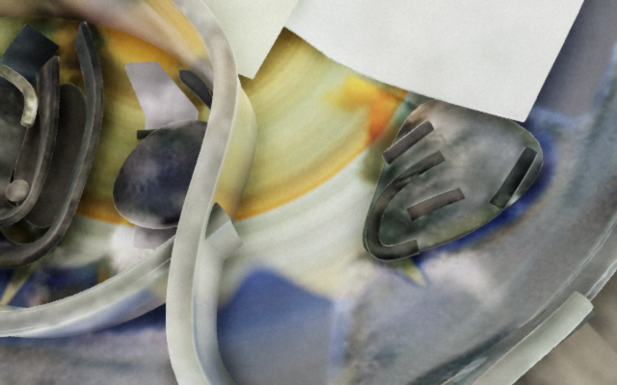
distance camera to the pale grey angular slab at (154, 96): 214 mm.
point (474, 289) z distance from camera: 186 mm.
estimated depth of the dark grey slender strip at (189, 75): 212 mm.
